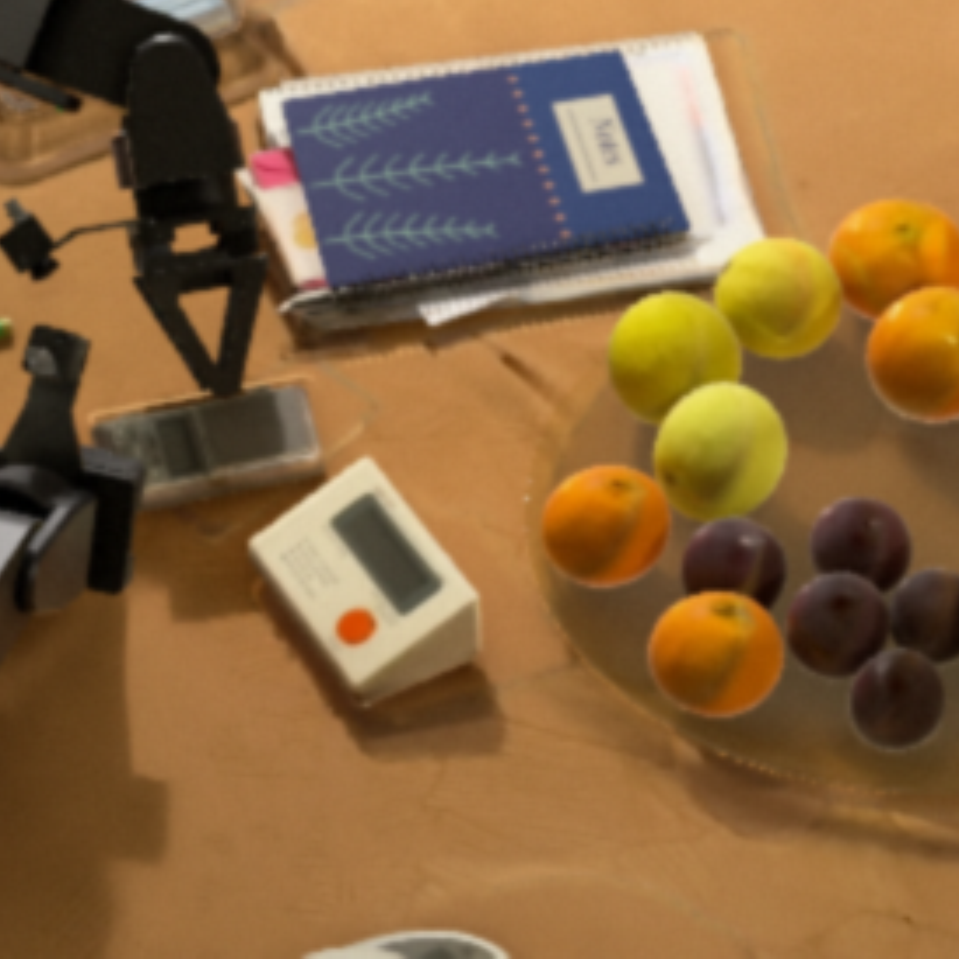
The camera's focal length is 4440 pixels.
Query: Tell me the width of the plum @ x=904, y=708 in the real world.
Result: approx. 0.2 ft
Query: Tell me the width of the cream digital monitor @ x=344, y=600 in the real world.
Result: approx. 0.3 ft
